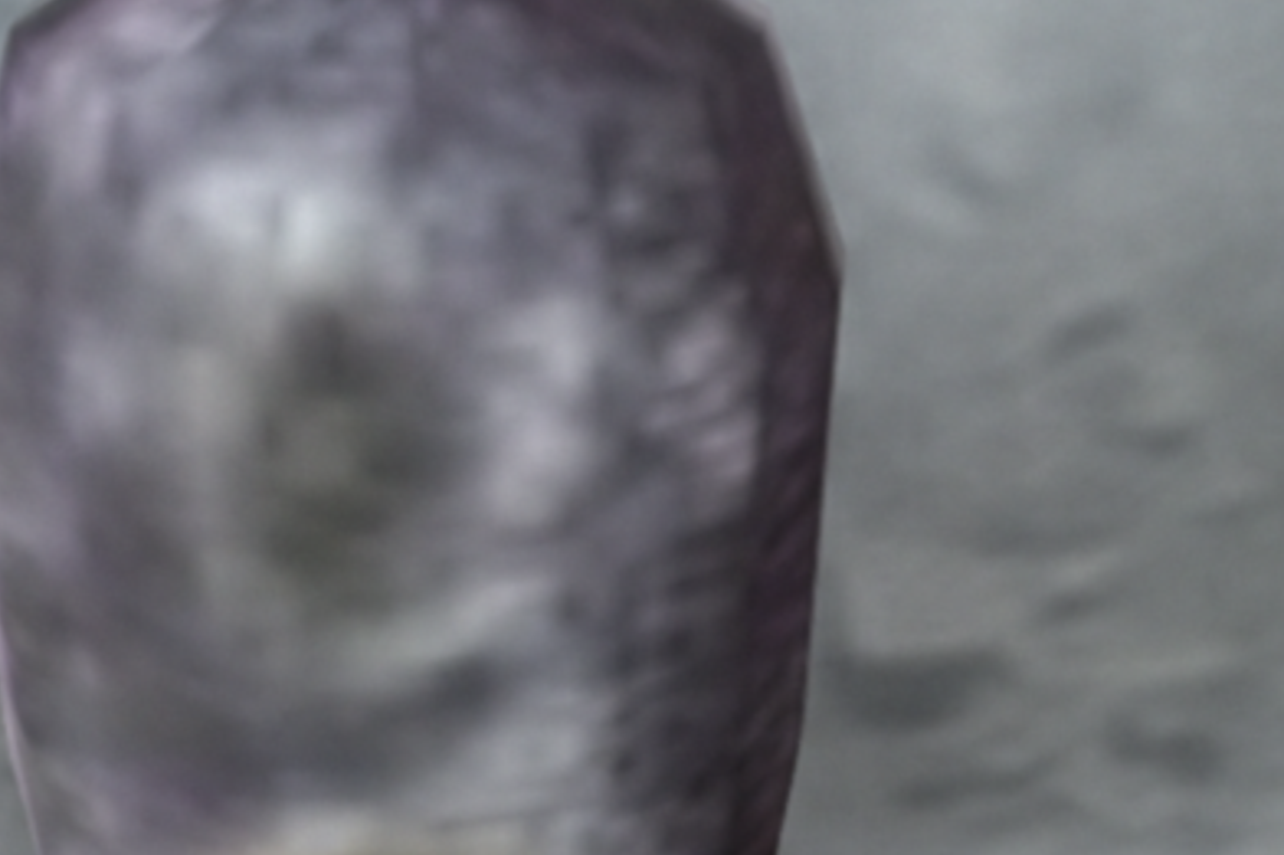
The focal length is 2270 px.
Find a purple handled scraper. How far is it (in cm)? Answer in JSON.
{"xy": [453, 325], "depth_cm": 7.7}
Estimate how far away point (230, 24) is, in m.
0.074
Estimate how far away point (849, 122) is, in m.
0.118
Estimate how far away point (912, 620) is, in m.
0.140
